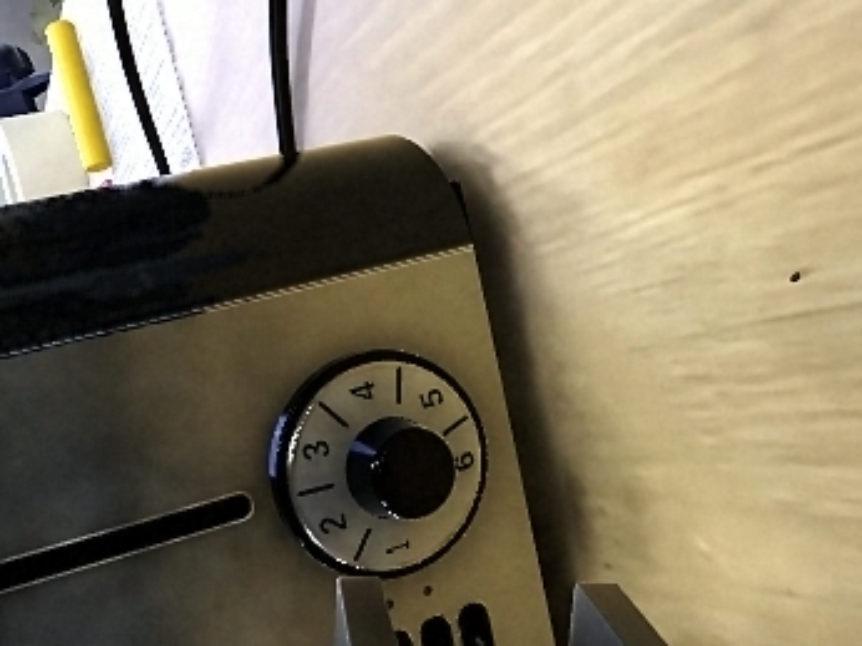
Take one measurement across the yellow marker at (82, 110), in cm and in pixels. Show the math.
True size ≈ 9.9 cm
Opposite edges: (57, 20), (100, 171)
Size in pixels = sqrt((100 - 57)^2 + (171 - 20)^2) = 157 px
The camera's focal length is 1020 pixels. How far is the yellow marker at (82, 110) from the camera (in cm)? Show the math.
Depth = focal length * true size / size in pixels = 1020 * 9.9 / 157 = 64.3 cm
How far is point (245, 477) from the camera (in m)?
0.22
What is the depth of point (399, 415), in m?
0.22
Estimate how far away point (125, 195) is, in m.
0.23
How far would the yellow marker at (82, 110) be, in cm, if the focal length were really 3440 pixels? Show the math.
Depth = focal length * true size / size in pixels = 3440 * 9.9 / 157 = 216.9 cm
